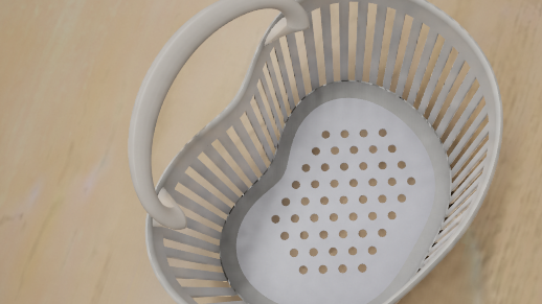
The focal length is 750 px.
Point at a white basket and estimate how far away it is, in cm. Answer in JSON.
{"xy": [425, 211], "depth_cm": 35.2}
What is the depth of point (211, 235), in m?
0.334
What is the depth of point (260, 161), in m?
0.336
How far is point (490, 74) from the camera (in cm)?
27.1
